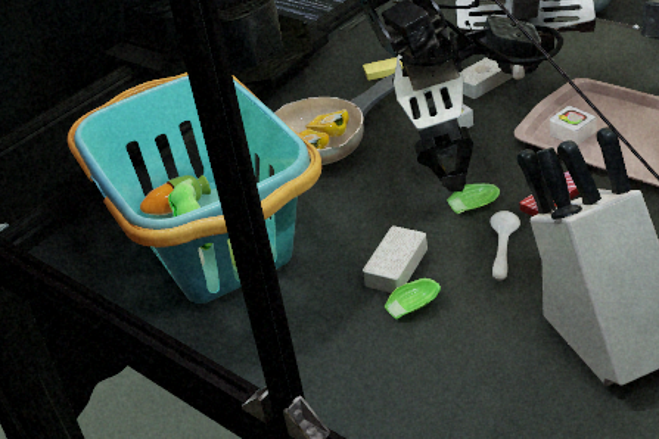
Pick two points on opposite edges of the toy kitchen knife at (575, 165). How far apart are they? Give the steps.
True size ≈ 5.6 cm
Endpoints: (563, 141), (595, 204)
Size in pixels = √((595 − 563)² + (204 − 141)²) = 71 px
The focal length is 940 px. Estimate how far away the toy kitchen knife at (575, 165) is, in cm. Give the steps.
Distance from the camera = focal length × true size ÷ size in pixels = 940 × 5.6 ÷ 71 = 74.1 cm
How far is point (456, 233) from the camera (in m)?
0.947
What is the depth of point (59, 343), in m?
1.419
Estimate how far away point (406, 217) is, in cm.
98.0
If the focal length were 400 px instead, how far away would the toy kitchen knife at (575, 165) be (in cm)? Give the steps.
Distance from the camera = focal length × true size ÷ size in pixels = 400 × 5.6 ÷ 71 = 31.5 cm
